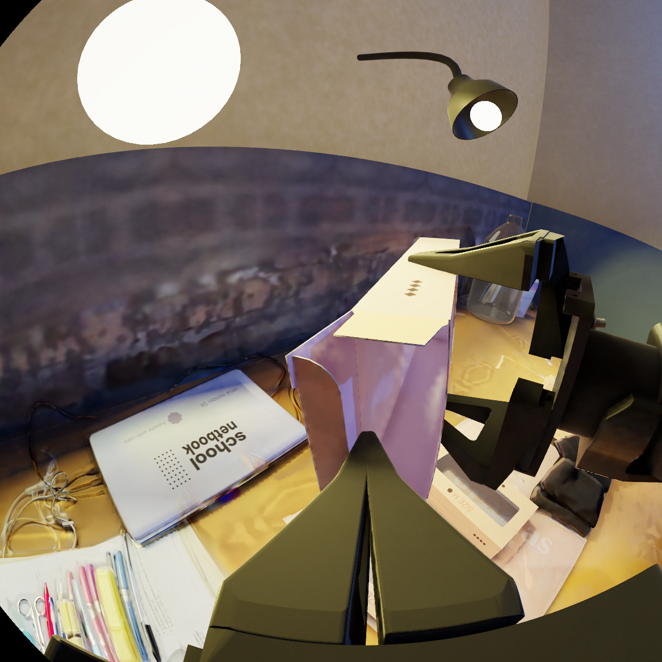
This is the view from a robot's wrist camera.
In the eye-in-hand camera, the up/down gap between the gripper's aim and the closed laptop at (174, 468) is 0.227 meters down.
The black garment at (547, 502) lies ahead of the gripper tips, along the gripper axis, by 0.152 meters.
The gap from the gripper tips to point (120, 539) is around 0.392 meters.
Only counting the approach direction, the closed laptop at (174, 468) is forward of the fingertip plane by 0.159 meters.
The gap from the gripper tips to point (512, 272) is around 0.088 meters.
